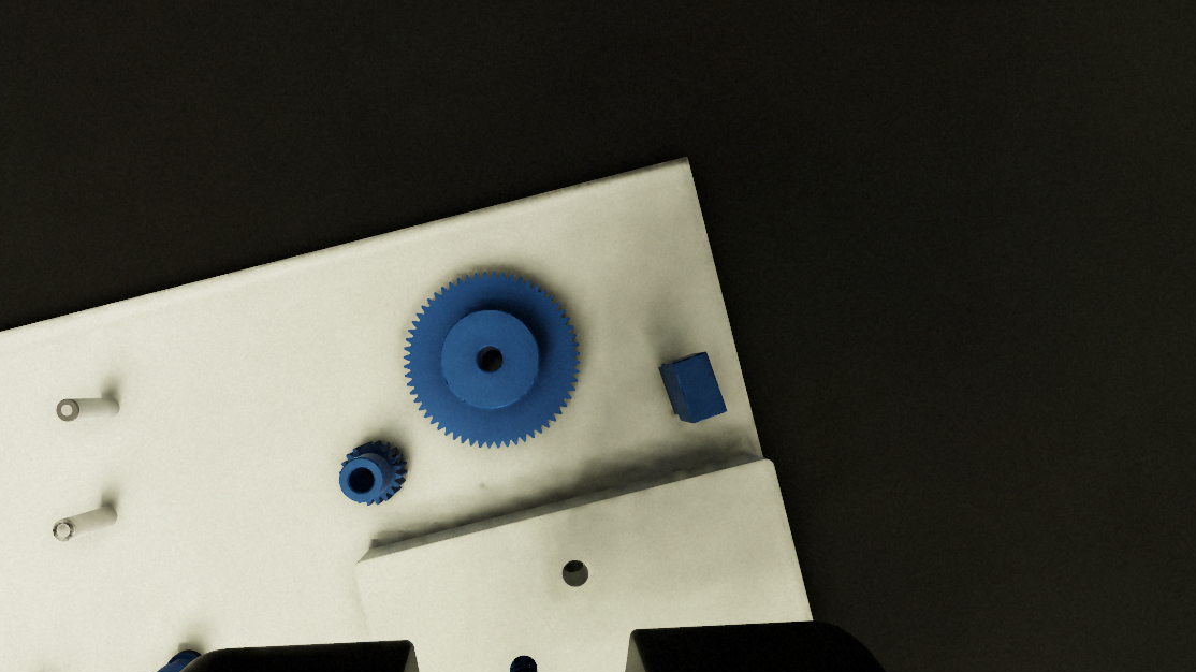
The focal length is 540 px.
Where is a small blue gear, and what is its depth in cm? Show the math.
Location: (382, 466)
Opposite edges: (360, 445), (384, 500)
Apparent size = sqrt((384 - 360)^2 + (500 - 445)^2) = 60 px
Physical size: about 2.1 cm
Distance from the camera = focal length * physical size / apparent size = 540 * 2.1 / 60 = 18.9 cm
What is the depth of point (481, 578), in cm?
18.5
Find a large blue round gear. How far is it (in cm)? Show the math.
Location: (527, 398)
Opposite edges: (482, 275), (501, 444)
Apparent size = sqrt((501 - 482)^2 + (444 - 275)^2) = 170 px
Physical size: about 5.9 cm
Distance from the camera = focal length * physical size / apparent size = 540 * 5.9 / 170 = 18.7 cm
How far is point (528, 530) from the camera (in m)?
0.185
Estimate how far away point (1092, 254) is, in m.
0.204
